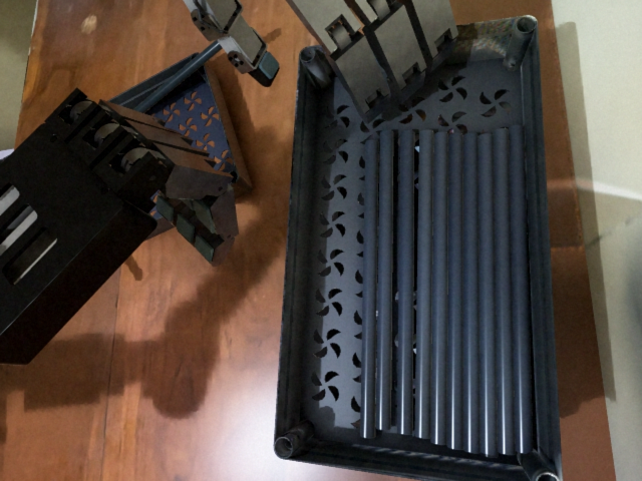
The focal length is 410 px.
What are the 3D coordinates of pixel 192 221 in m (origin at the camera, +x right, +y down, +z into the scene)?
(-0.113, -0.016, 0.364)

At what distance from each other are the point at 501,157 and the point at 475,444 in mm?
226

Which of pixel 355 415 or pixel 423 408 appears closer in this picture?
pixel 423 408

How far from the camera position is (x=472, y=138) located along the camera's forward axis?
354mm

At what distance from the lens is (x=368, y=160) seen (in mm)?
376

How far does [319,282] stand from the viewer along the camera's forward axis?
1.244 feet

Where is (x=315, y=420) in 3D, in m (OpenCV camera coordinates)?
(-0.005, 0.155, 0.356)

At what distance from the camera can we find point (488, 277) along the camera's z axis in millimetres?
329

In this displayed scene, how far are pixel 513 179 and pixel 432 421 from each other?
204 millimetres

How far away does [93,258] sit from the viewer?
0.244 meters

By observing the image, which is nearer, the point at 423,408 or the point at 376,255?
the point at 423,408

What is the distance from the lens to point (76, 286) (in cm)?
24.7

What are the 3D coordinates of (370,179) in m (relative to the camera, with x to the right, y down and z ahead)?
(0.045, -0.054, 0.371)

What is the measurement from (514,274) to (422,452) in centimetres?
15.9

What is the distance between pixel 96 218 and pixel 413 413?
273 mm

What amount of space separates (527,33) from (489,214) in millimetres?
144

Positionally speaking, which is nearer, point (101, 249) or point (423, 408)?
point (101, 249)

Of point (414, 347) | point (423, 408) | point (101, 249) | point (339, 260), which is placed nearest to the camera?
point (101, 249)

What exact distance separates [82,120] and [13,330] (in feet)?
0.430

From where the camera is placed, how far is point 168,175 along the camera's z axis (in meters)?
0.257

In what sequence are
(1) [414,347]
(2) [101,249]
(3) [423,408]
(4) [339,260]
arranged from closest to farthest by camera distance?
(2) [101,249], (3) [423,408], (1) [414,347], (4) [339,260]

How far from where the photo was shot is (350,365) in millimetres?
357

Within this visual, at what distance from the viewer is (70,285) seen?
24.3cm
